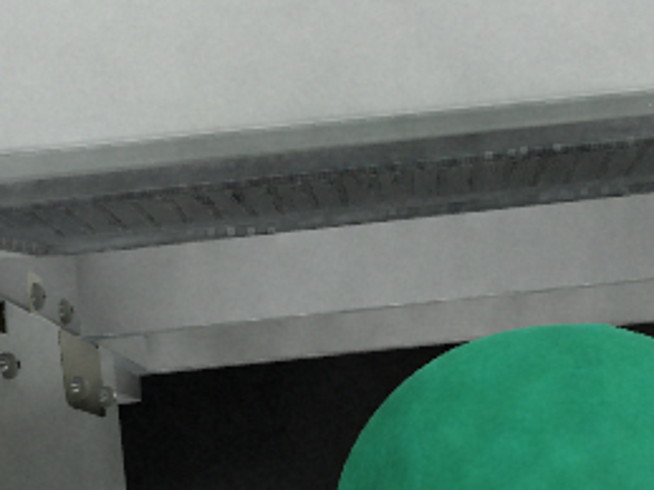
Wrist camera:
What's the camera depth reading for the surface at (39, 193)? 9.6 in.
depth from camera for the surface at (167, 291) 19.0 in.
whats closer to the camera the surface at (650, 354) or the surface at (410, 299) The surface at (650, 354).
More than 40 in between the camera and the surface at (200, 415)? No.
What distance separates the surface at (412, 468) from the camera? 5.7 in.
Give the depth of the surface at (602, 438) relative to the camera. 5.4 in.
